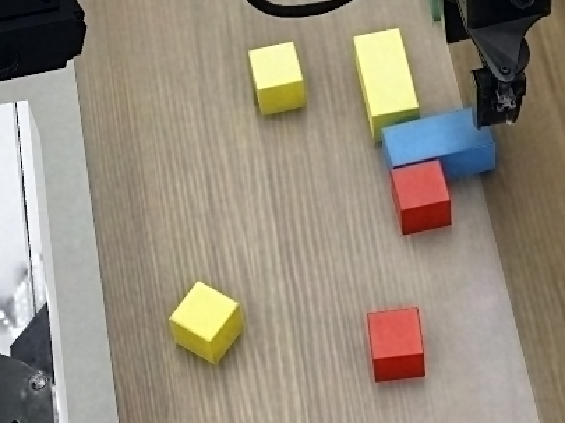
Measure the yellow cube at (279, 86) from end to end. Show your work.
Actual span ≈ 3.9 cm
Edge pixels: (270, 46), (284, 109)
Span in pixels = sqrt((284 - 270)^2 + (109 - 46)^2) = 65 px
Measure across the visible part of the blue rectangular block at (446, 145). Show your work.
Actual span ≈ 6.4 cm
Edge pixels: (385, 160), (492, 135)
Span in pixels = sqrt((492 - 385)^2 + (160 - 135)^2) = 110 px
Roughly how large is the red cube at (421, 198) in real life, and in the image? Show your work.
Actual span ≈ 3.9 cm
Edge pixels: (414, 164), (428, 230)
Span in pixels = sqrt((428 - 414)^2 + (230 - 164)^2) = 67 px
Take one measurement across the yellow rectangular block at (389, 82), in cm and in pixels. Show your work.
Actual span ≈ 2.9 cm
Edge pixels: (362, 89), (411, 78)
Span in pixels = sqrt((411 - 362)^2 + (89 - 78)^2) = 50 px
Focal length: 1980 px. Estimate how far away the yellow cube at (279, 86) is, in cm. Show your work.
Distance = focal length * actual span / span in pixels = 1980 * 3.9 / 65 = 118.8 cm
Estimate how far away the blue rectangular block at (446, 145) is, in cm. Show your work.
Distance = focal length * actual span / span in pixels = 1980 * 6.4 / 110 = 115.2 cm
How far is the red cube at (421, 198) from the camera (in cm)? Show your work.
Distance = focal length * actual span / span in pixels = 1980 * 3.9 / 67 = 115.3 cm
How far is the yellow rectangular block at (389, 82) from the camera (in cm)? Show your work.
Distance = focal length * actual span / span in pixels = 1980 * 2.9 / 50 = 114.8 cm
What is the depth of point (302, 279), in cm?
113.7
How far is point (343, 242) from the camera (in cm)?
114.8
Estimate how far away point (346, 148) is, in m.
1.180
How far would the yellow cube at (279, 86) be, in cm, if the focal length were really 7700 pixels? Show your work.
Distance = focal length * actual span / span in pixels = 7700 * 3.9 / 65 = 462.0 cm
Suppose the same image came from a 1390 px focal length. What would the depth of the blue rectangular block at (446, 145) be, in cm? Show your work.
Distance = focal length * actual span / span in pixels = 1390 * 6.4 / 110 = 80.9 cm
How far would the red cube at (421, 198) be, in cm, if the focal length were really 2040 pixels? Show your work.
Distance = focal length * actual span / span in pixels = 2040 * 3.9 / 67 = 118.7 cm
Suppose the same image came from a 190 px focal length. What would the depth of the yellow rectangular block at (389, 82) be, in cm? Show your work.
Distance = focal length * actual span / span in pixels = 190 * 2.9 / 50 = 11.0 cm
